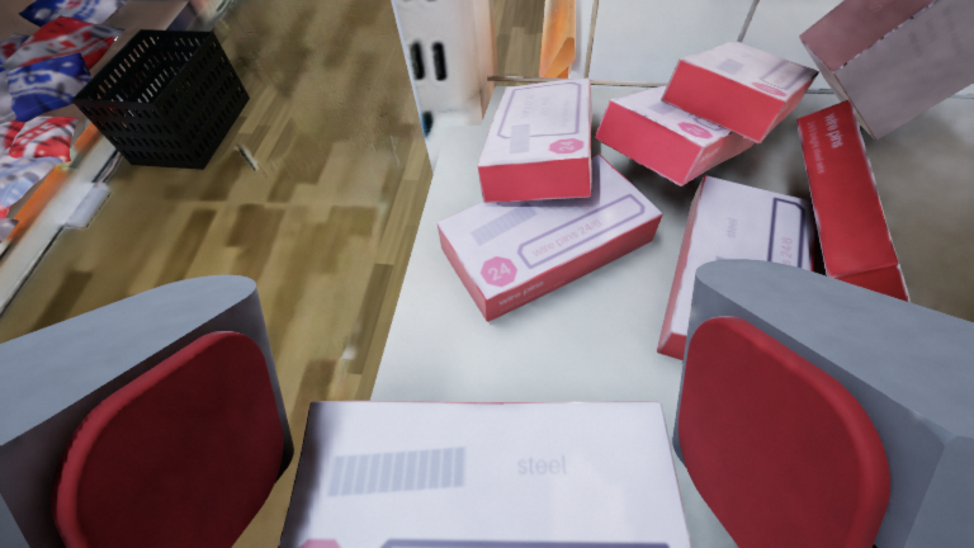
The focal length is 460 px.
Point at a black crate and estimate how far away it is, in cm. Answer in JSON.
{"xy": [195, 140], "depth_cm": 155.3}
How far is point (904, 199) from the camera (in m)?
0.169
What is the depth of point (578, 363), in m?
0.138
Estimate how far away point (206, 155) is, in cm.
160.5
